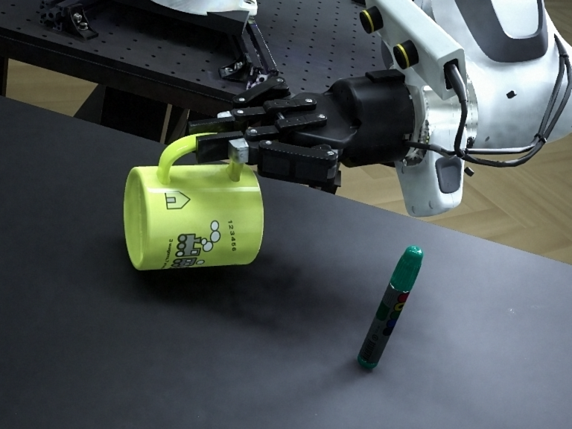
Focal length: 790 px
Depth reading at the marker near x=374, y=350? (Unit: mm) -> 627
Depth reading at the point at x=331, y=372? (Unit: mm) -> 627
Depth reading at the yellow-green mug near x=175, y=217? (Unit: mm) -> 616
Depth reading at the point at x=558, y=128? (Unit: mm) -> 688
